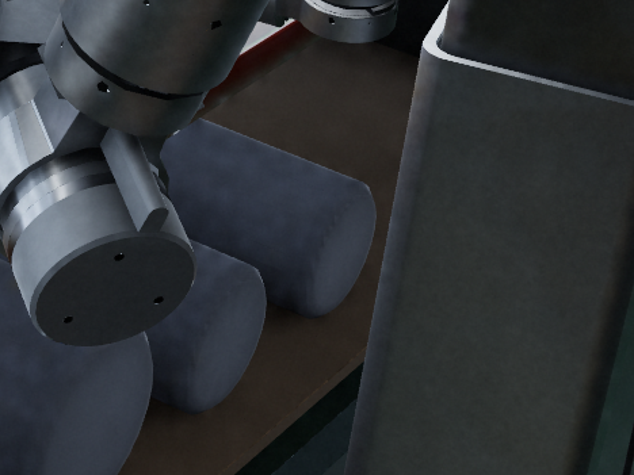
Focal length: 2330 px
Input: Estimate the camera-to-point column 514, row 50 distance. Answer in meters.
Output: 1.27 m from the camera.
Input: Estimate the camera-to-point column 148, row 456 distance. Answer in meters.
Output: 2.39 m from the camera.
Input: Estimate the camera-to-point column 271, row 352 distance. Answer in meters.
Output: 2.60 m from the camera.
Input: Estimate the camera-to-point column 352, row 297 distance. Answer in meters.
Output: 2.72 m from the camera.
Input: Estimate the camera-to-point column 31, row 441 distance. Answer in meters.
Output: 2.14 m from the camera.
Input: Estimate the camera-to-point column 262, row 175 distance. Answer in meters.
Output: 2.61 m from the camera.
